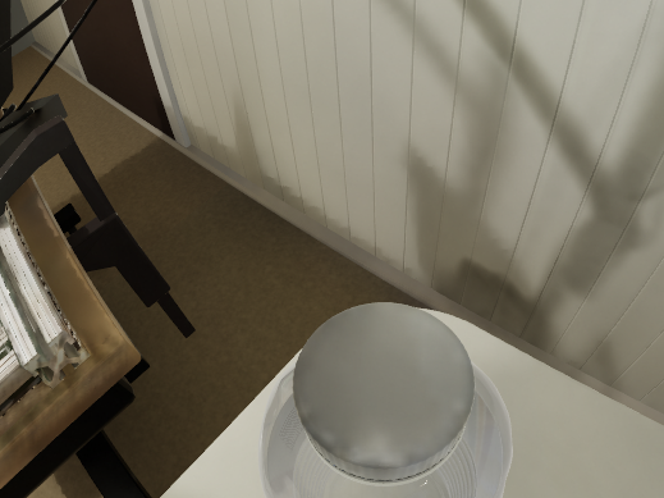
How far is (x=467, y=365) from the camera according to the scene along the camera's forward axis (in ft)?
0.236

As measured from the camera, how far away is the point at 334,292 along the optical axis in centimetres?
119.8

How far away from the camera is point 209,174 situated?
151.8 centimetres

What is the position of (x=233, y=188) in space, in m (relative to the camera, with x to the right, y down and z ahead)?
(-0.315, -0.186, 1.466)

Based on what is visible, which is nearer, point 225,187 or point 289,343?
point 289,343

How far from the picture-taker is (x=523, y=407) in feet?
0.818

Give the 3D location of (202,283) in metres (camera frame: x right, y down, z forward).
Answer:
(-0.351, 0.097, 1.249)

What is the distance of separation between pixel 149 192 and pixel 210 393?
75.3cm

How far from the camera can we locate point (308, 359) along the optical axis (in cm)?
7.5

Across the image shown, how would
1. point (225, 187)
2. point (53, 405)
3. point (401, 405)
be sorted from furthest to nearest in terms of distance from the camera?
point (225, 187)
point (53, 405)
point (401, 405)

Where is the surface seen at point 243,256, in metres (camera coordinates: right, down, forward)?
(-0.245, 0.023, 1.295)

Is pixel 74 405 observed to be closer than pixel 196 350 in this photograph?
Yes

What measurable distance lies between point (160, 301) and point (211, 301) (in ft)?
2.364

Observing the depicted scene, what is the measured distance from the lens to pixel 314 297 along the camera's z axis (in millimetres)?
1194

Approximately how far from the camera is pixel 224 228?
1.365 metres

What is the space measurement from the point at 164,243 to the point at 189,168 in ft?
1.073

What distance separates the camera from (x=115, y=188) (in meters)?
1.520

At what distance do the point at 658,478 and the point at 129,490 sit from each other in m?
0.884

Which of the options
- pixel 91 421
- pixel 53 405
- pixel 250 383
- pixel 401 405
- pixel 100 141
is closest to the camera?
pixel 401 405

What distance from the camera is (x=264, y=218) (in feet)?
4.518

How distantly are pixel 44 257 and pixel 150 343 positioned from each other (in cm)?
87.8
